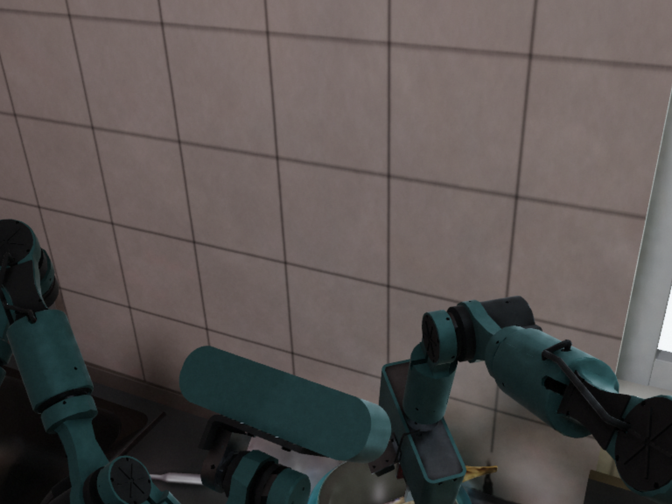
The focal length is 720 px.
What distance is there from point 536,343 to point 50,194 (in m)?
0.91

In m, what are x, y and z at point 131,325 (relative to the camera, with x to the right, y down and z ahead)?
(-0.353, 0.128, 1.252)

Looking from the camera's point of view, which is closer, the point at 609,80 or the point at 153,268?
the point at 609,80

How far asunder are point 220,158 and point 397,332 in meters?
0.34

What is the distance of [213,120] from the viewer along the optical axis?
3.182 feet

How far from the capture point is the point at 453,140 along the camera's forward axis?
823 millimetres

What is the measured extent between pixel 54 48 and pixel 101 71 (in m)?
0.09

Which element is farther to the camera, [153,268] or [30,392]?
[153,268]

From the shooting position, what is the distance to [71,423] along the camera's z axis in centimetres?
70.7

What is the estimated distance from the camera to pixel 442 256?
90.1 centimetres

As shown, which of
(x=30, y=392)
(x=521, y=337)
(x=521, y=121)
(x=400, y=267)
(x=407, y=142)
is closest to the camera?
(x=521, y=337)

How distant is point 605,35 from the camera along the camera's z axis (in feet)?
2.30

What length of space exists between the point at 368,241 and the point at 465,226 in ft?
0.45

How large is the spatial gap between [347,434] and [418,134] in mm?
463

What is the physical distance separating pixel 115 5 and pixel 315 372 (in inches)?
23.08

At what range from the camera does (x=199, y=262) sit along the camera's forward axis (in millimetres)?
1106

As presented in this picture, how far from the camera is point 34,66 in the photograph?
1.08m

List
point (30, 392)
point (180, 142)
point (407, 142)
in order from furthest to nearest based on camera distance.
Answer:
point (180, 142), point (407, 142), point (30, 392)

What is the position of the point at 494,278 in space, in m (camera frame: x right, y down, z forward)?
(0.196, 0.033, 0.880)

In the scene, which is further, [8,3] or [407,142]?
[8,3]

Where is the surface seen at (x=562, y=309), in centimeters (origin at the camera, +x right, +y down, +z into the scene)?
(27.2, 6.9, 85.6)

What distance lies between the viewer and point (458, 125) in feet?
2.67

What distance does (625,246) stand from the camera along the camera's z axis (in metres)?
0.79
